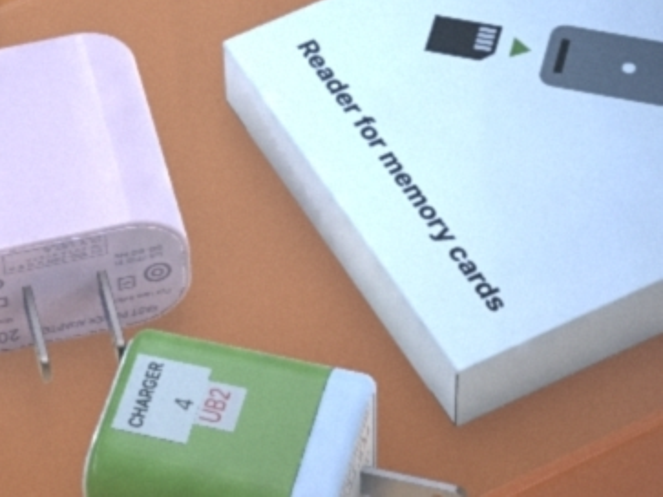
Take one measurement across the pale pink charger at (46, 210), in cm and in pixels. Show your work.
True span ≈ 5.1 cm
Edge pixels: (9, 47), (76, 337)
Span in the image = √((76 − 9)² + (337 − 47)²) = 298 px
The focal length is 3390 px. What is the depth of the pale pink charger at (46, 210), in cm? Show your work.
Distance from the camera = focal length × true span ÷ span in the image = 3390 × 5.1 ÷ 298 = 58.0 cm
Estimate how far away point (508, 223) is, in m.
0.56
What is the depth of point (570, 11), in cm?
59.1
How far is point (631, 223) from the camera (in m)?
0.56
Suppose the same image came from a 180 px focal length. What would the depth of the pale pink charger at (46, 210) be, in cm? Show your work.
Distance from the camera = focal length × true span ÷ span in the image = 180 × 5.1 ÷ 298 = 3.1 cm
